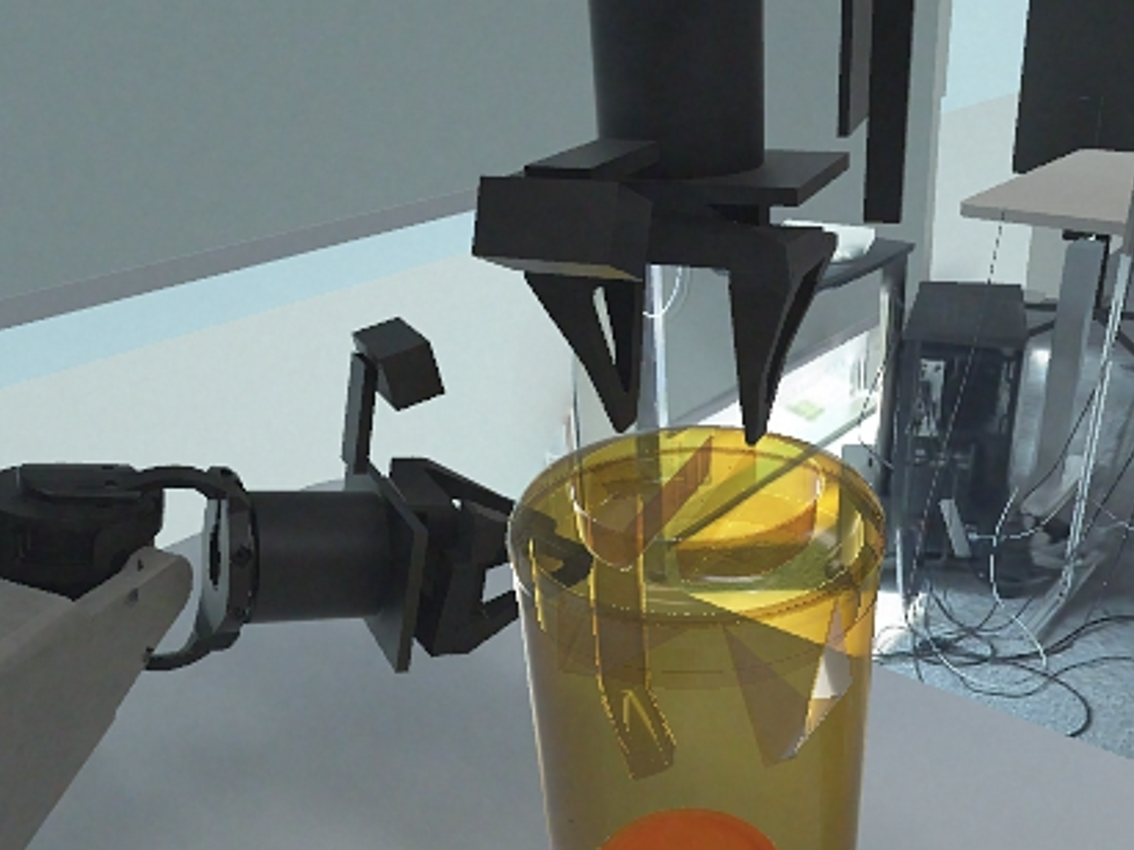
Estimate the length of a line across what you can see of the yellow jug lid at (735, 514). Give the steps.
Actual span ≈ 13.8 cm
Endpoints: (527, 581), (860, 474)
Apparent span = sqrt((860 - 527)^2 + (581 - 474)^2) = 350 px
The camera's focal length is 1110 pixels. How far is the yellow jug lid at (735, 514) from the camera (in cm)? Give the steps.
Distance from the camera = focal length * actual span / apparent span = 1110 * 13.8 / 350 = 43.8 cm
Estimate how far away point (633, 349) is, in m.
0.429
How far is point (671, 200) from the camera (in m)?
0.355
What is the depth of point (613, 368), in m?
0.414
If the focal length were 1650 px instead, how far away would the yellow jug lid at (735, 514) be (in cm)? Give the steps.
Distance from the camera = focal length * actual span / apparent span = 1650 * 13.8 / 350 = 65.1 cm
